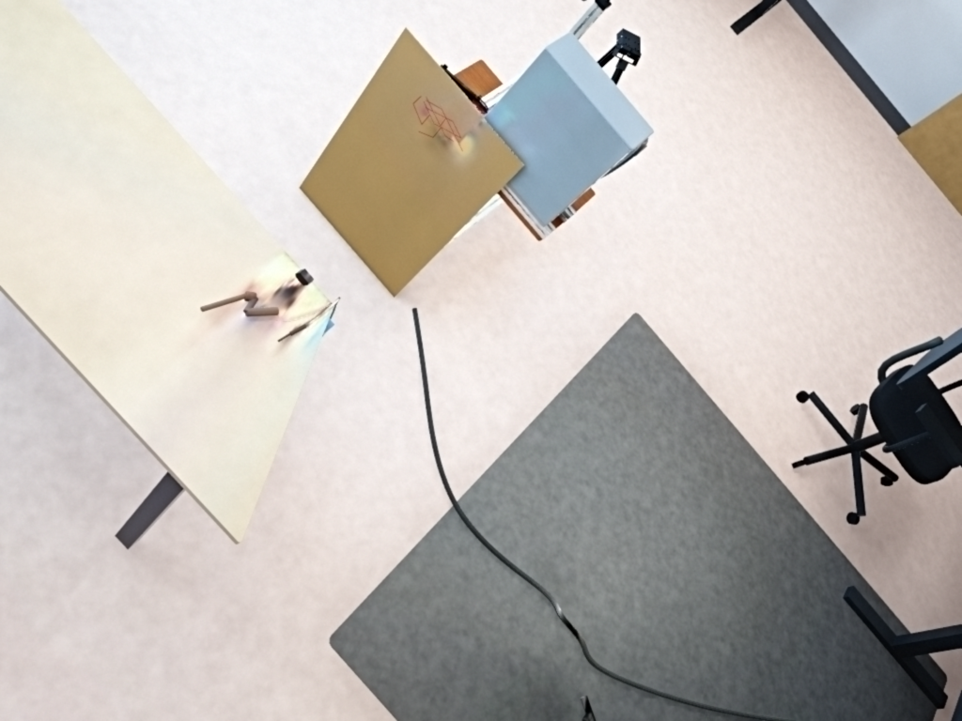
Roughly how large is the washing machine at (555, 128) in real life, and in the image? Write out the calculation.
Physical size ≈ 36.6 cm
Edges: (515, 80), (599, 180)
Size in the image = √((599 − 515)² + (180 − 80)²) = 131 px
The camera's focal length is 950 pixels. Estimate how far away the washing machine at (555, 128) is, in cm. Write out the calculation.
Distance = focal length × physical size ÷ size in the image = 950 × 36.6 ÷ 131 = 265.4 cm
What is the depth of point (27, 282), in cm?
210.1
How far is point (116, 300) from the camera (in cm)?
218.8
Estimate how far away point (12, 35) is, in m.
2.317
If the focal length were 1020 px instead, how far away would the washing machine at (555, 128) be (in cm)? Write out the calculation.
Distance = focal length × physical size ÷ size in the image = 1020 × 36.6 ÷ 131 = 285.0 cm
